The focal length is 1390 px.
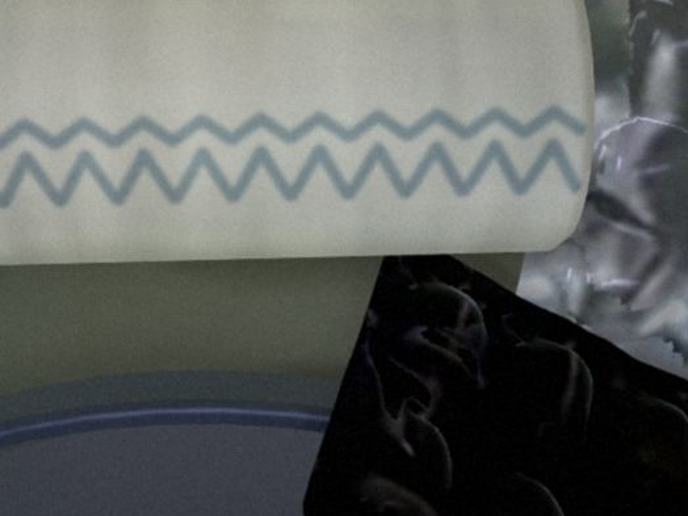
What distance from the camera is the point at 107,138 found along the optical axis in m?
0.15

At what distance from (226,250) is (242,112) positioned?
0.02 metres

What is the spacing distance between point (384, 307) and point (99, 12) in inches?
2.27

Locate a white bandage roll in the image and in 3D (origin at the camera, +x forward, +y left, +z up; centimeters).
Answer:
(229, 158), at (15.3, 1.3, 1.1)

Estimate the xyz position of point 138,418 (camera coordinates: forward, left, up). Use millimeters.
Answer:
(175, 26, -20)

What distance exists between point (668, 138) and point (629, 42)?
14 mm

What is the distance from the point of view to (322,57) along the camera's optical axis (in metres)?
0.15

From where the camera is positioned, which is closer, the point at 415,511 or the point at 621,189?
the point at 415,511

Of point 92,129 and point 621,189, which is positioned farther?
point 621,189

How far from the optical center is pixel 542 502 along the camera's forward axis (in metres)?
0.18

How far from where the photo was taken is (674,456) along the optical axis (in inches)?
7.48

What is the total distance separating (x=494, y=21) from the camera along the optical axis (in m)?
0.16

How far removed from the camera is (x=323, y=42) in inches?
6.04

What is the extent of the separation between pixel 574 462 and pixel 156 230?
66mm

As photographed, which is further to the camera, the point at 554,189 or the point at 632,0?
the point at 632,0

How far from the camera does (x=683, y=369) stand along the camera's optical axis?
20.6cm

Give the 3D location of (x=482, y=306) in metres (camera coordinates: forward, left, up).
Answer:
(0.195, -0.019, -0.007)

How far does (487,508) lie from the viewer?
175 millimetres
